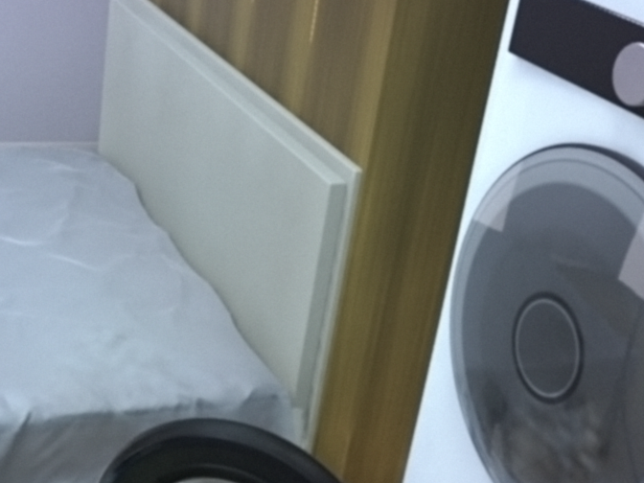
(1) What's the depth of the washing machine door @ (593, 257) in this frame, in feet? Tell me briefly.
Solution: About 4 ft from the camera.
(2) Out of the spot at pixel (256, 424) and the spot at pixel (624, 147), which is closer in? Answer in a sentence.
Solution: I'd say the spot at pixel (624, 147).
(3) Which is farther away in this picture, the spot at pixel (534, 2) or the spot at pixel (45, 367)? Answer in a sentence.
Solution: It's the spot at pixel (45, 367).
(4) Are the camera and the spot at pixel (540, 83) less than 9 ft apart? Reply YES or NO.
Solution: YES
(5) Checking: how far is the spot at pixel (463, 31) from my camera right now, in feet? Answer in a sentence.
Solution: That's 7 ft.
(6) Need depth of the spot at pixel (393, 397) from the camera. (in feet) Answer in a sentence.
Solution: I'd say 8 ft.
